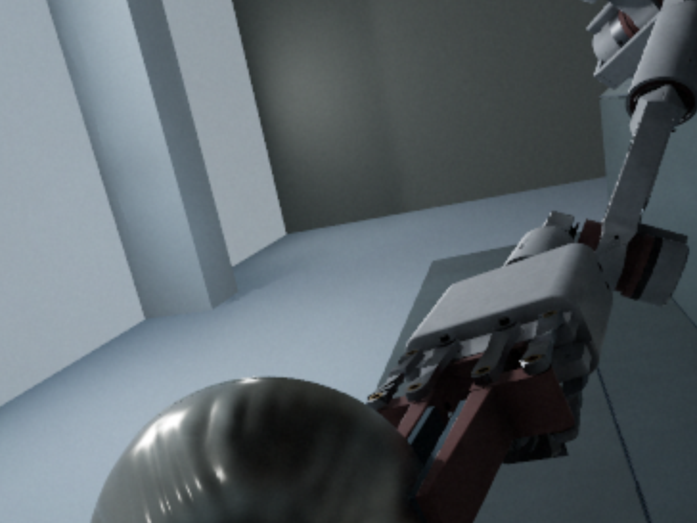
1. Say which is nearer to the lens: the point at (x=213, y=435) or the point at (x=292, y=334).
point at (x=213, y=435)
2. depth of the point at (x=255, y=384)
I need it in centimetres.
17.7
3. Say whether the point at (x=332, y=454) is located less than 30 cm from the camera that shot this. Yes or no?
yes
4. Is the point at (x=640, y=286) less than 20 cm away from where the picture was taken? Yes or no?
no
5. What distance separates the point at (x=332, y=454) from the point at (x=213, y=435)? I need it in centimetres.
3.4
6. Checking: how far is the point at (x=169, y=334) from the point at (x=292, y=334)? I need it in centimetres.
48.4
